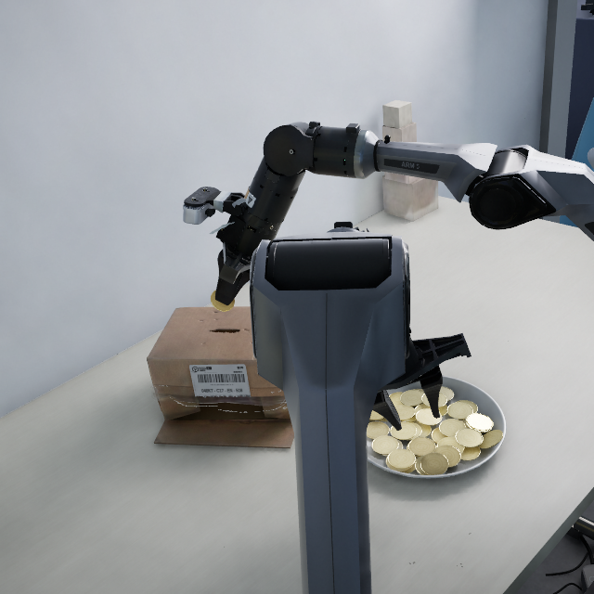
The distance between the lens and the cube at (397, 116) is 1.381 m.
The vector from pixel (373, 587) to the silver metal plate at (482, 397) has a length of 0.319 m.
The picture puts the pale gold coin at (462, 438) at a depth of 0.886 m.
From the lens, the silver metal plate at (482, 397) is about 0.945 m away.
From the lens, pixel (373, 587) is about 0.727 m away.
